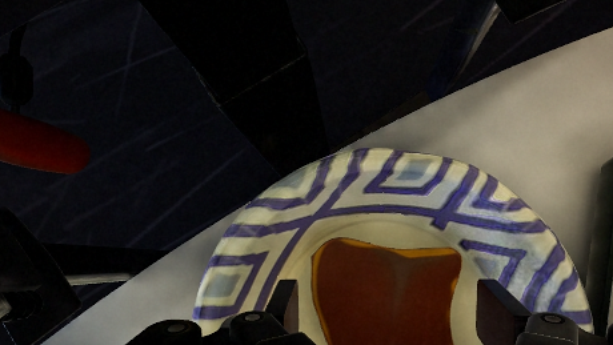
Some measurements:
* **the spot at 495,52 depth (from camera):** 988 millimetres.
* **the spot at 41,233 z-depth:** 1005 millimetres.
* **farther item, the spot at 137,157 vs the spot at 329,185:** The spot at 137,157.
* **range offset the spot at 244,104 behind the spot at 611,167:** 165 millimetres.
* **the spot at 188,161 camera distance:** 1006 millimetres.
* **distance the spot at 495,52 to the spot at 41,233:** 1115 millimetres.
